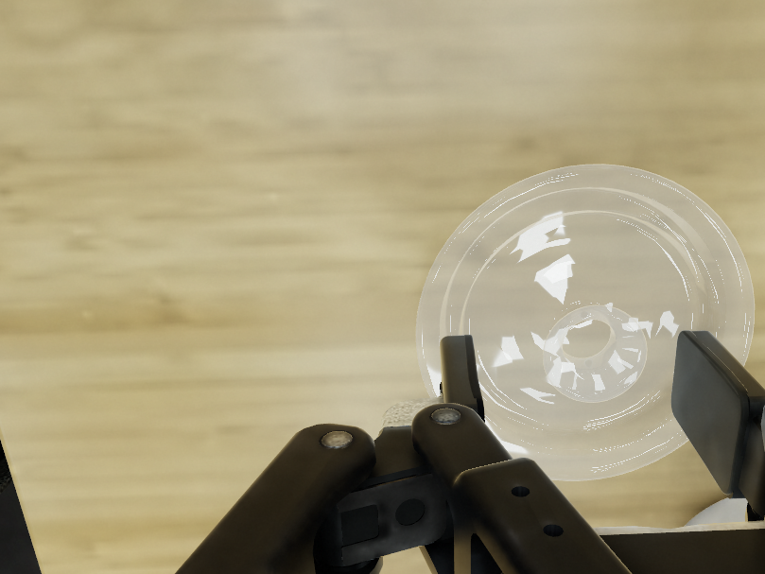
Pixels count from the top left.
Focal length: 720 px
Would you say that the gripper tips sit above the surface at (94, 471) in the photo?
yes

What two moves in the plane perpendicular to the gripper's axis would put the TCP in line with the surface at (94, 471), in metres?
0.138 left; 0.050 down

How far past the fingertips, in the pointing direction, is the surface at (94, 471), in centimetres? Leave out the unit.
3.5

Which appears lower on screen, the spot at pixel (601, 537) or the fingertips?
the spot at pixel (601, 537)

